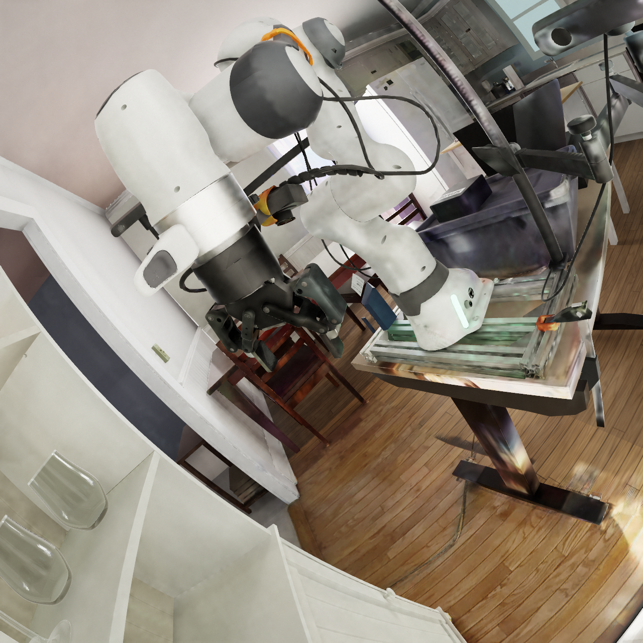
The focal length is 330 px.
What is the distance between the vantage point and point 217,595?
420 millimetres

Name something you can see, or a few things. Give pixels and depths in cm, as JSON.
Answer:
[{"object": "stemless glass", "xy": [80, 507], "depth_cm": 29.2}, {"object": "box", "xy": [476, 195], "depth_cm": 72.9}, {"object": "chair", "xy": [296, 362], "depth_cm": 220.2}]

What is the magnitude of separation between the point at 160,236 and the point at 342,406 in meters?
2.134

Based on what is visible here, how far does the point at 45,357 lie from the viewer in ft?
1.137

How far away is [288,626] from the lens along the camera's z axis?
31.1cm

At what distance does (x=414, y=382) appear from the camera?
0.805m

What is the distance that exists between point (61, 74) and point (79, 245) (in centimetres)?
102.0

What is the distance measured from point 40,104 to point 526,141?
6.990 feet

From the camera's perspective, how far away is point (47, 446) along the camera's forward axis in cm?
36.1

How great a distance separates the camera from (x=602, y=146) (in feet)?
0.746

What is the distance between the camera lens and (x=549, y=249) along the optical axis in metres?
0.536

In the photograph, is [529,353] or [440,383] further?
[440,383]

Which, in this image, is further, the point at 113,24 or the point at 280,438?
the point at 280,438

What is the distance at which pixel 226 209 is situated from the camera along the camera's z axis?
253 millimetres

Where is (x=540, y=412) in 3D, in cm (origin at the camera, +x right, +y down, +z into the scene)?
(41.0, 16.9, 51.2)

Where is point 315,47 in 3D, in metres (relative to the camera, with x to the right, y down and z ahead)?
(-0.011, -0.501, 0.464)

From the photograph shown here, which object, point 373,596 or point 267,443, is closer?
point 373,596

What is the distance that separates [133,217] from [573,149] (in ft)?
3.640
